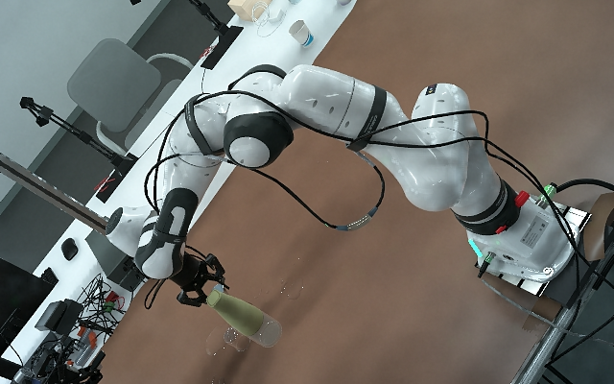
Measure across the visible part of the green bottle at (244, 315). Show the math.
Real size: about 7.0 cm
Edges: (236, 330), (251, 305)
Apparent size = sqrt((251 - 236)^2 + (330 - 305)^2) = 29 px
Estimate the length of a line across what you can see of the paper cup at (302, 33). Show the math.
Real size: about 10.2 cm
Edges: (293, 24), (313, 44)
Apparent size = sqrt((313 - 293)^2 + (44 - 24)^2) = 28 px
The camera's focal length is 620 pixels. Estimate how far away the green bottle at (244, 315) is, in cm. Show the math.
Distance = focal length * real size / apparent size = 620 * 7.0 / 29 = 149.7 cm
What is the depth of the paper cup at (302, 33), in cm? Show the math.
Distance = focal length * real size / apparent size = 620 * 10.2 / 28 = 225.9 cm
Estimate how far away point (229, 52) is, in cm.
258.1
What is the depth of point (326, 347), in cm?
148.0
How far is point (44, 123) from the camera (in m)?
2.56
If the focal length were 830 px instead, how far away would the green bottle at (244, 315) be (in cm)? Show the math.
Distance = focal length * real size / apparent size = 830 * 7.0 / 29 = 200.3 cm
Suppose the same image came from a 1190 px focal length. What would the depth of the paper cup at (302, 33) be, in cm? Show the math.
Distance = focal length * real size / apparent size = 1190 * 10.2 / 28 = 433.5 cm
